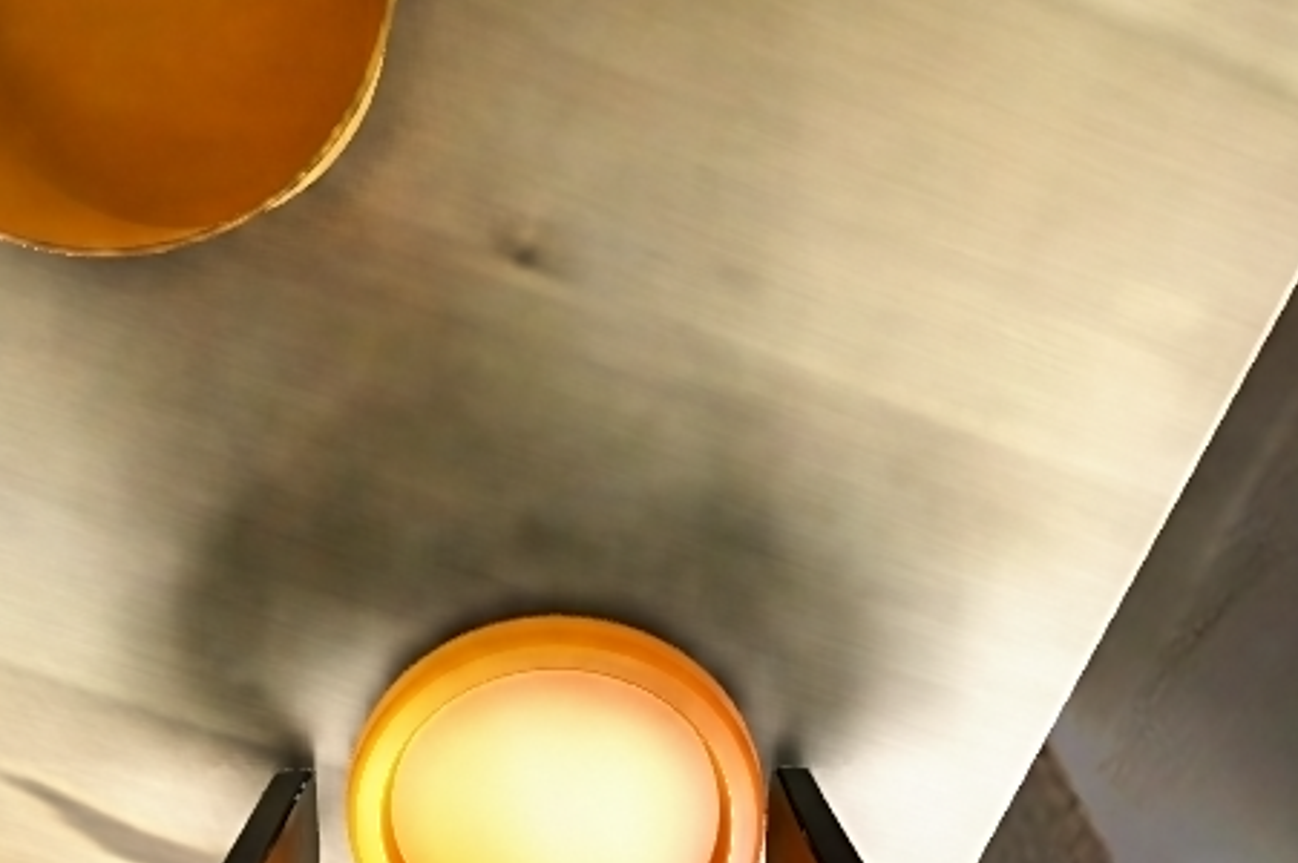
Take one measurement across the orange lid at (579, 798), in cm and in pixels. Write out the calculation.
Real size ≈ 7.6 cm
Endpoints: (345, 798), (762, 798)
Size in pixels = 762 - 345 = 417 px
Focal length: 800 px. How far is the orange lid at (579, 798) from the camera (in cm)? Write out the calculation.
Distance from the camera = focal length × real size / size in pixels = 800 × 7.6 / 417 = 14.6 cm
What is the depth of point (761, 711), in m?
0.15
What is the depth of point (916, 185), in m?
0.13
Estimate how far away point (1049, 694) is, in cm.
14.9
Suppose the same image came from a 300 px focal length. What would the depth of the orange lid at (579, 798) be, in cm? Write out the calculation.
Distance from the camera = focal length × real size / size in pixels = 300 × 7.6 / 417 = 5.5 cm
